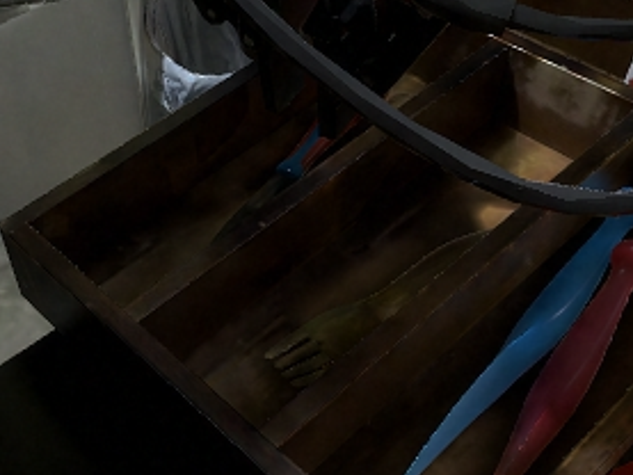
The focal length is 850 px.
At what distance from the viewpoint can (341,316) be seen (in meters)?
0.35

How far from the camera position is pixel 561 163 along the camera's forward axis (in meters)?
0.42

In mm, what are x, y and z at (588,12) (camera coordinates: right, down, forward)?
(131, -111, 458)

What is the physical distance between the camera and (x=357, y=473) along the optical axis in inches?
12.12

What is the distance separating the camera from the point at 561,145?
0.42m

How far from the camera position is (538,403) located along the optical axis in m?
0.32

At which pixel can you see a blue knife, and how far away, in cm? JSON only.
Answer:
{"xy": [563, 291], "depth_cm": 35.5}

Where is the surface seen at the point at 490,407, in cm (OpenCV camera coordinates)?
(6.3, 6.4, 33.0)

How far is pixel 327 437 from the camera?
29.8cm

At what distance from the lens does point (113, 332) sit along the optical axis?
29.2 centimetres

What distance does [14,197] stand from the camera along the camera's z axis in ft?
4.08

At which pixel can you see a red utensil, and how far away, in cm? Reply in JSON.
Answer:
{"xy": [540, 407], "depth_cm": 31.2}
